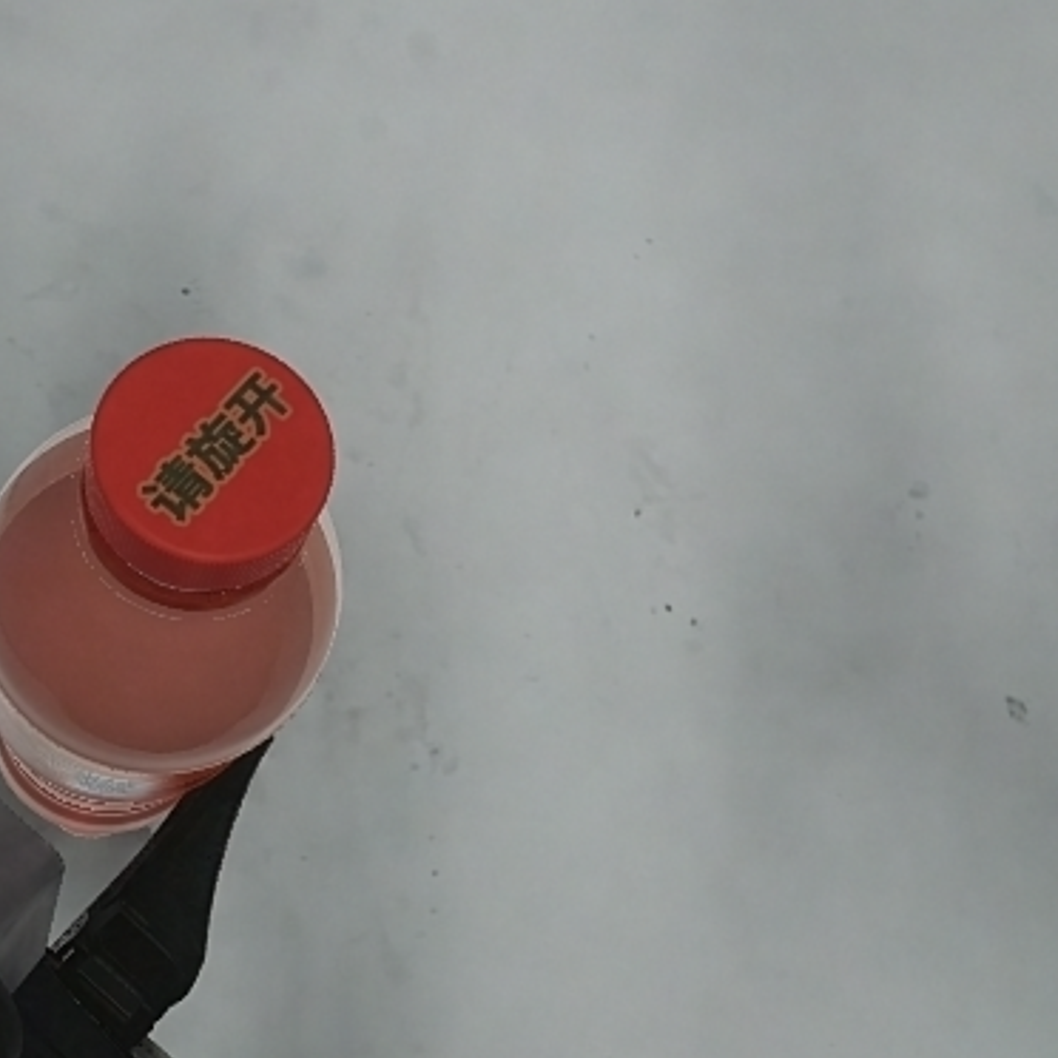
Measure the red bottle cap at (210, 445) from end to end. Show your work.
True size ≈ 3.1 cm
Endpoints: (210, 339), (210, 590)
Apparent size = 590 - 339 = 251 px
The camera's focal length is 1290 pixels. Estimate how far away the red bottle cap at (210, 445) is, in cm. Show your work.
Depth = focal length * true size / apparent size = 1290 * 3.1 / 251 = 15.9 cm
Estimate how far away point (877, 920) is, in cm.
43.7
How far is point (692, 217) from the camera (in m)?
0.507
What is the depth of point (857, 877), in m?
0.440
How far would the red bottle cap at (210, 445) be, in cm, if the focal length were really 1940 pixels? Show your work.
Depth = focal length * true size / apparent size = 1940 * 3.1 / 251 = 24.0 cm
